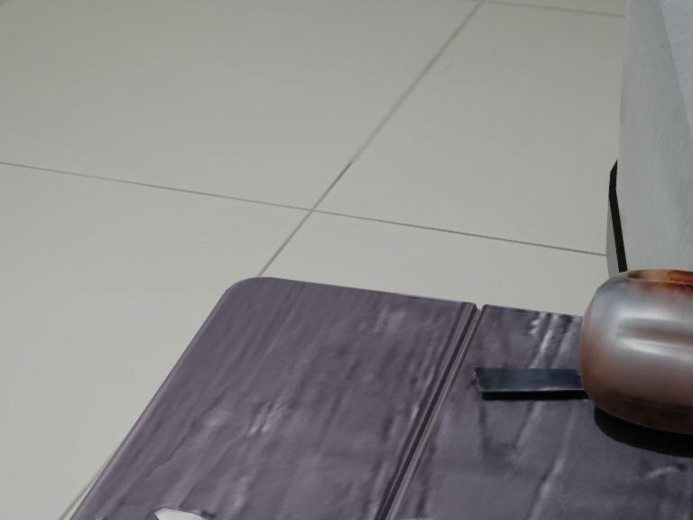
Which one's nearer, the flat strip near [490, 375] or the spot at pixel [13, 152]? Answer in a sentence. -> It looks like the flat strip near [490, 375] is nearer.
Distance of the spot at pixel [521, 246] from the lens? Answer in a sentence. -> The depth is 118.8 centimetres.
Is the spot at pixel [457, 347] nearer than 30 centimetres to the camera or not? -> No
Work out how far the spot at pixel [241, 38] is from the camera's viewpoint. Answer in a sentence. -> It's about 152.1 centimetres away.
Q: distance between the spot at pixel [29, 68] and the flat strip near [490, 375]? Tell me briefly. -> ~116.0 centimetres
